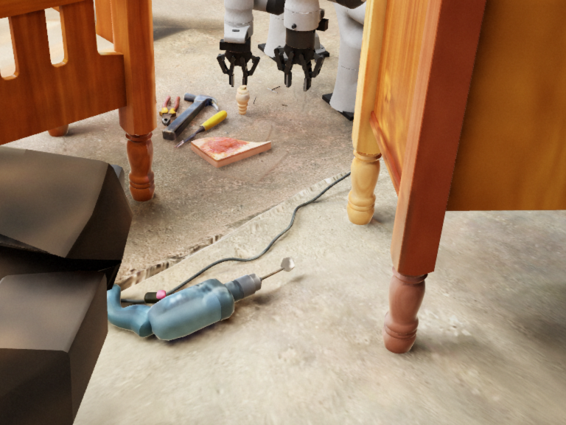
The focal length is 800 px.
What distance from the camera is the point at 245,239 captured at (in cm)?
183.6

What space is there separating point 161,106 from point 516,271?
1.242m

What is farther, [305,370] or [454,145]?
[305,370]

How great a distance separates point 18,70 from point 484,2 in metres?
0.985

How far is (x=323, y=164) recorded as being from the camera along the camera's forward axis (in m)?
2.250

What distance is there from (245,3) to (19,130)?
2.853 feet

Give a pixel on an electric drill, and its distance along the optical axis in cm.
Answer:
(174, 312), 152.1 cm

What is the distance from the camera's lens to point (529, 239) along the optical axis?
6.205ft

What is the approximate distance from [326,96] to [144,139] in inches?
32.39

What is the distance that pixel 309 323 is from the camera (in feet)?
5.273

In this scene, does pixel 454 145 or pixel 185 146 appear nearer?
pixel 454 145

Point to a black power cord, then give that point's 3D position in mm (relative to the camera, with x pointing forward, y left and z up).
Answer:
[244, 260], at (1759, 85, -104)

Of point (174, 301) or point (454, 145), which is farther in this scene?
point (174, 301)

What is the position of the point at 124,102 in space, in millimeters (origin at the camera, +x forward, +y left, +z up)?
(1887, 375, 258)

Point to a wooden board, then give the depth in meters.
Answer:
[212,151], 2.236 meters

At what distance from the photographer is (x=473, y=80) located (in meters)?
1.257

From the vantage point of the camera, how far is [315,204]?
197.2 cm

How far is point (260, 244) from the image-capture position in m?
1.823

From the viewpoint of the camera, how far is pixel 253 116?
2.482 metres

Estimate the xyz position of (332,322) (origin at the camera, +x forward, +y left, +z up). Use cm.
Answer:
(161.4, -9.9, -22.0)
